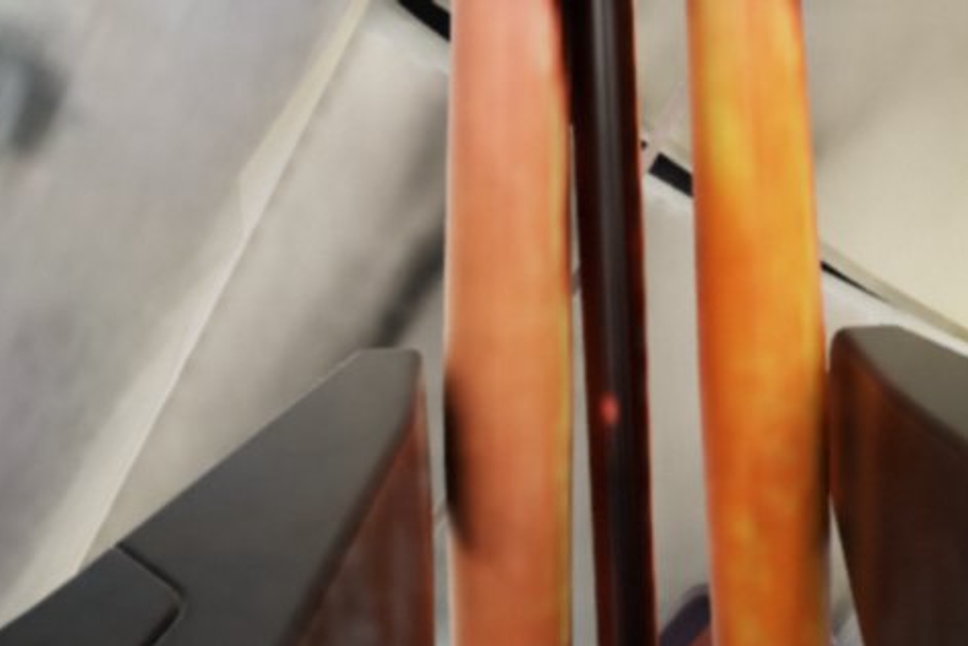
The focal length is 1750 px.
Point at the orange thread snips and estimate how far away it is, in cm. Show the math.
Position in the image: (514, 363)
Endpoints: (444, 442), (829, 437)
Span in the image = sqrt((829 - 444)^2 + (442 - 437)^2) = 385 px
Physical span: about 2.4 cm
Depth = focal length * physical span / span in the image = 1750 * 2.4 / 385 = 10.9 cm
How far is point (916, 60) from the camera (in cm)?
13.7
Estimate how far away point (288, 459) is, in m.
0.088
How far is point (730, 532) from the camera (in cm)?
10.9
